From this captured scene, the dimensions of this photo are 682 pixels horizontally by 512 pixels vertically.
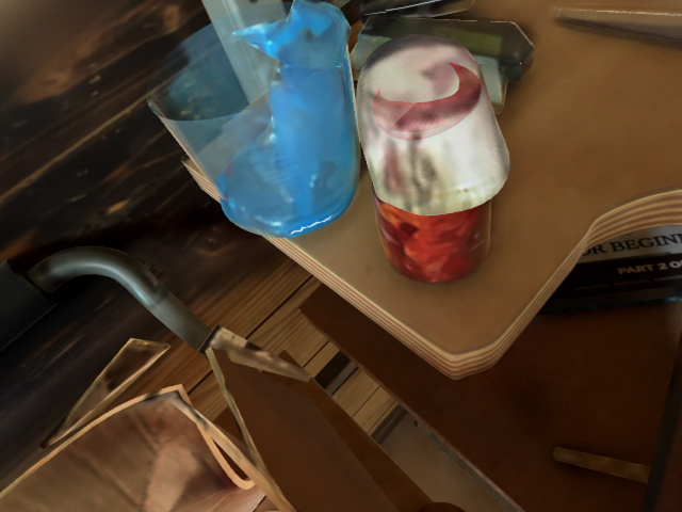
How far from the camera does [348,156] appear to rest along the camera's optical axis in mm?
147

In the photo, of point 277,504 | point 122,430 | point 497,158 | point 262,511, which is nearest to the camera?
point 497,158

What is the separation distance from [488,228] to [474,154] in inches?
1.74

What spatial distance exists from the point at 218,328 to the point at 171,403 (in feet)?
0.118

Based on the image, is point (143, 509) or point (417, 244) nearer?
point (417, 244)

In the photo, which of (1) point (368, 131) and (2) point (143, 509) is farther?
(2) point (143, 509)

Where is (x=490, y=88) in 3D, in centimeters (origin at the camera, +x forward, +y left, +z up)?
(16.3, -5.7, 6.4)

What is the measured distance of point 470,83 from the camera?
0.090m

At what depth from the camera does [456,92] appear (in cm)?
9.0

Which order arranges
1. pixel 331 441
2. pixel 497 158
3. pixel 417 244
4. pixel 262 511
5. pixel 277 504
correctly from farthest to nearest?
1. pixel 262 511
2. pixel 331 441
3. pixel 277 504
4. pixel 417 244
5. pixel 497 158

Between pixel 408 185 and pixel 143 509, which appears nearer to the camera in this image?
pixel 408 185

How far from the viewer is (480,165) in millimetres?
79

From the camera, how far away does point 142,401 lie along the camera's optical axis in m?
0.177

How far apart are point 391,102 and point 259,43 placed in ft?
0.264

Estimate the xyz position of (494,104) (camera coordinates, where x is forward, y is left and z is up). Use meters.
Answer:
(0.159, -0.058, 0.057)

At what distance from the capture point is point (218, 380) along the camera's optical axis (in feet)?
0.544

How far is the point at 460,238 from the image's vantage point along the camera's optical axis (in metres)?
0.111

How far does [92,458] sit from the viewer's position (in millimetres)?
182

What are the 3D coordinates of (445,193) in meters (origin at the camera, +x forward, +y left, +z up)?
(0.079, -0.019, 0.012)

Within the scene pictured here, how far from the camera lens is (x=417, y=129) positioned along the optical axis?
3.41 inches

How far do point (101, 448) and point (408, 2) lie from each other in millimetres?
246

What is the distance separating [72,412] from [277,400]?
0.089 m

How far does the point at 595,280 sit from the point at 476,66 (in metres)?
0.235
